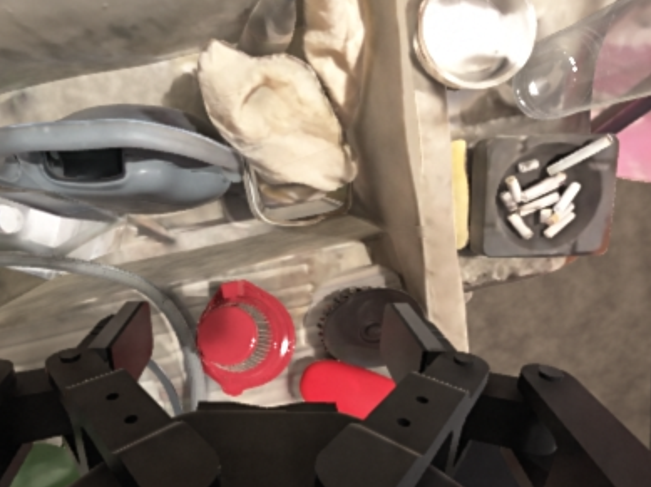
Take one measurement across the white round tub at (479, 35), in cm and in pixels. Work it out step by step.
Real size ~ 7.9 cm
Edges: (415, 26), (535, 26)
Size in the image = 535 - 415 = 120 px
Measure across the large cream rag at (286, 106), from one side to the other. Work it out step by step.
Real size ~ 10.3 cm
Edges: (226, 139), (322, 88)
Size in the image = sqrt((322 - 226)**2 + (139 - 88)**2) = 109 px
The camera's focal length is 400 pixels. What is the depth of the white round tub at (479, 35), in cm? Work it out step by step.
Distance from the camera = focal length * real size / size in the image = 400 * 7.9 / 120 = 26.3 cm
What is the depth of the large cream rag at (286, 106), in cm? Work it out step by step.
Distance from the camera = focal length * real size / size in the image = 400 * 10.3 / 109 = 37.8 cm
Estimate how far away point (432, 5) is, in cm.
28.1
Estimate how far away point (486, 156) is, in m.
0.314
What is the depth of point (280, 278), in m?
0.410
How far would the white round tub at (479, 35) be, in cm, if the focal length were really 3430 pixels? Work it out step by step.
Distance from the camera = focal length * real size / size in the image = 3430 * 7.9 / 120 = 225.8 cm
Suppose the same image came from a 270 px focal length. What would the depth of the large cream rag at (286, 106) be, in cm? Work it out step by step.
Distance from the camera = focal length * real size / size in the image = 270 * 10.3 / 109 = 25.5 cm
